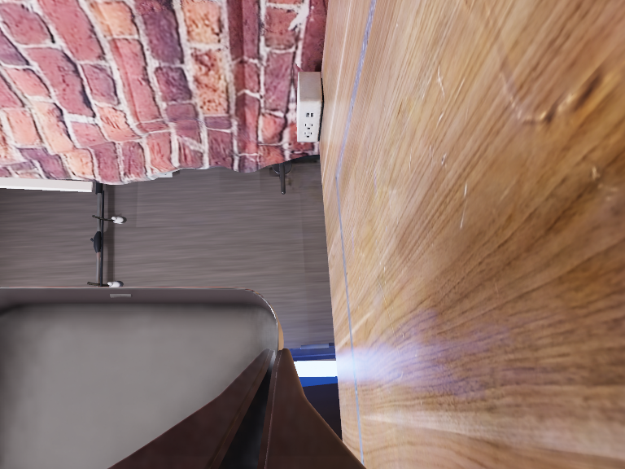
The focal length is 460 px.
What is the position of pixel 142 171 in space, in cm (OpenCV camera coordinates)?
(-45.1, -16.7, 121.2)

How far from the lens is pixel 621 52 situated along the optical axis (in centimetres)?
12.4

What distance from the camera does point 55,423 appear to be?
13.0cm

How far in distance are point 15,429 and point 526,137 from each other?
19.4 cm

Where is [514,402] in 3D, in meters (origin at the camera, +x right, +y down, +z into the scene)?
(0.084, 0.070, 0.190)

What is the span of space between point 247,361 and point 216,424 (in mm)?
67

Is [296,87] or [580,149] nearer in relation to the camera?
[580,149]

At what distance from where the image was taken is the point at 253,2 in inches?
29.55

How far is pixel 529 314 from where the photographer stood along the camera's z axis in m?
0.175

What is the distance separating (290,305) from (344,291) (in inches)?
54.49

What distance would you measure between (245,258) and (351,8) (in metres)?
1.649

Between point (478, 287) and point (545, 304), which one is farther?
point (478, 287)

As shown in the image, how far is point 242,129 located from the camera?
41.89 inches

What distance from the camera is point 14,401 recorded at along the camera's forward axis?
0.435ft

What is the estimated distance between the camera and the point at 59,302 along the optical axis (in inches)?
5.55

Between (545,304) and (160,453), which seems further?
(545,304)

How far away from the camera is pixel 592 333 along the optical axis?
0.140m
